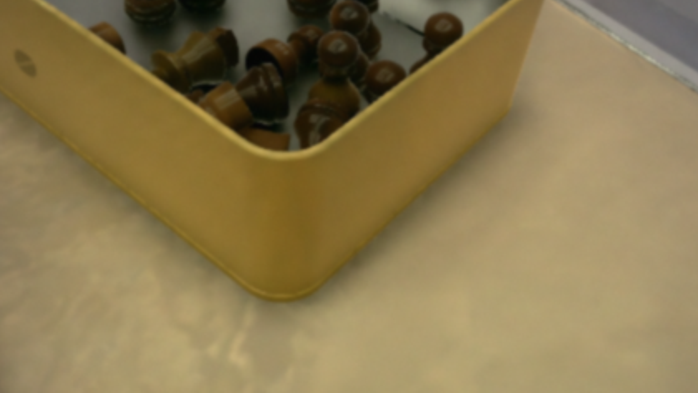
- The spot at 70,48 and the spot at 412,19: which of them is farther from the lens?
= spot at 412,19
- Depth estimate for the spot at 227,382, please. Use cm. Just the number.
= 16.1
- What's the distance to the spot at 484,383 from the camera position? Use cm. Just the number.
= 16.6
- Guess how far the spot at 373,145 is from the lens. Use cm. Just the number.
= 15.8
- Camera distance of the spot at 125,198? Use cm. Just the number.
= 19.4
